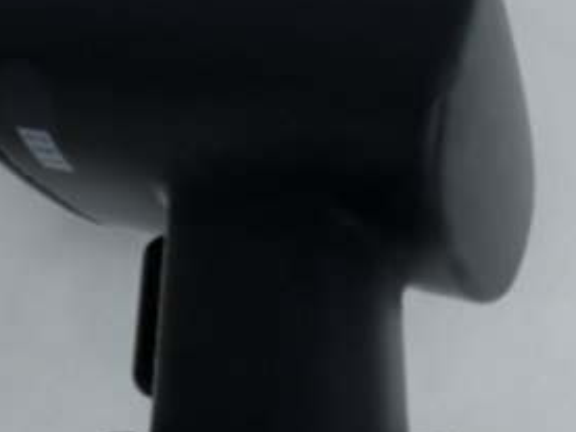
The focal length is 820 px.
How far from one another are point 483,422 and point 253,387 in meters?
0.113

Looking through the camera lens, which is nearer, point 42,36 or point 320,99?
point 320,99

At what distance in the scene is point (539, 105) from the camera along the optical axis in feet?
0.699

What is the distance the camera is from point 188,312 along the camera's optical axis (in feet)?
0.392

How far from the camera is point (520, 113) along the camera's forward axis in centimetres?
14.0

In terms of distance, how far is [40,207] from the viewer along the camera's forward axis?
0.215m

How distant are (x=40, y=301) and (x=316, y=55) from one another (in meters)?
0.131

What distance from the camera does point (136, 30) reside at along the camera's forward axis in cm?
12.3

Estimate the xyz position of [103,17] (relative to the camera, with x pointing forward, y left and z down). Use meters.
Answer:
(0.126, 0.028, -0.030)

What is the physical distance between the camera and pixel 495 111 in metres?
0.122

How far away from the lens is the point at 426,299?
0.685 ft

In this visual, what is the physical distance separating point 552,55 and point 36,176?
135 mm

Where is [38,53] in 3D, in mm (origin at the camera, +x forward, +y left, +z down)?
(130, 39, -25)

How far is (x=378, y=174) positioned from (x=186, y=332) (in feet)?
0.117

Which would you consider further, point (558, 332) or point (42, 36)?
point (558, 332)

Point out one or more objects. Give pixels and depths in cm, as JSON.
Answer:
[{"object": "black barcode scanner", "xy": [259, 103], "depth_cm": 11.3}]

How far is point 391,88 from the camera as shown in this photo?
10.3cm

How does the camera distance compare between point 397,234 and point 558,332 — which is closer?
point 397,234
